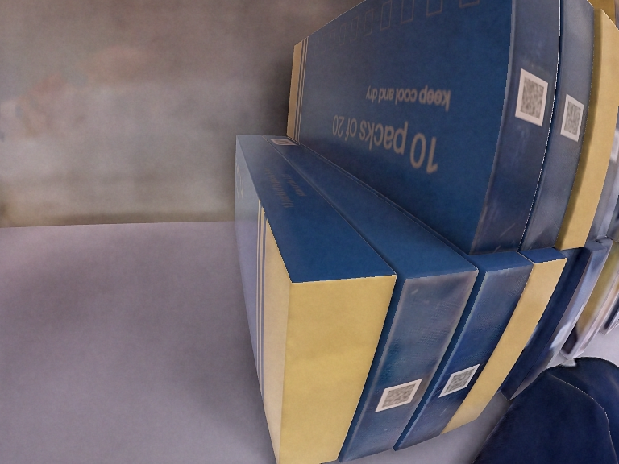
what depth is the surface at (x=306, y=460) at Answer: 10.5cm
I need to know which is nearer the camera, the surface at (x=26, y=288) or the blue box near (x=440, y=80). Answer: the blue box near (x=440, y=80)
Quick one: depth of the carton near (x=565, y=309)? Answer: 11.2cm
